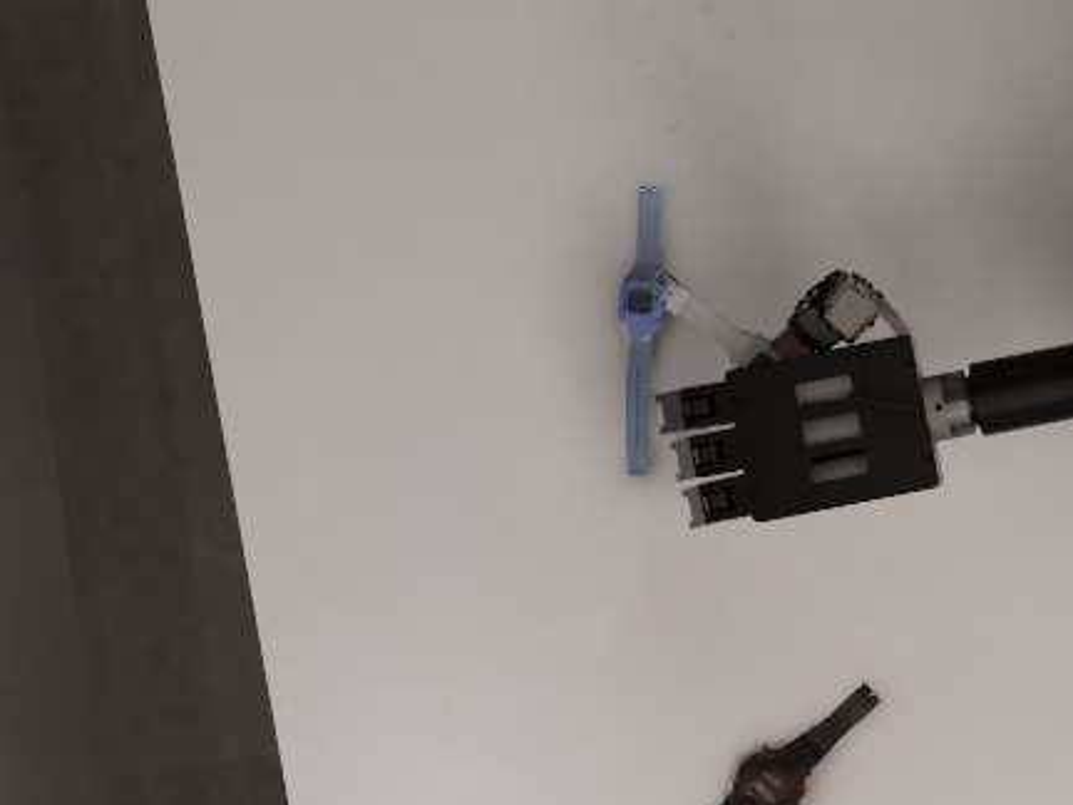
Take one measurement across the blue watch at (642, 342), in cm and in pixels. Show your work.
True span: about 21.6 cm
Edge pixels: (642, 186), (642, 476)
Span in the image = 476 - 186 = 290 px
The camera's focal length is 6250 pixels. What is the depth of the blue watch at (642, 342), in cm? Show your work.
Depth = focal length * true span / span in the image = 6250 * 21.6 / 290 = 465.5 cm
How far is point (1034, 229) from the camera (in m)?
4.55
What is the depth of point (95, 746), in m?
5.31
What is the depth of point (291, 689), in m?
4.53
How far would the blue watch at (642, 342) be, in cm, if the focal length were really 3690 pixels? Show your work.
Depth = focal length * true span / span in the image = 3690 * 21.6 / 290 = 274.8 cm
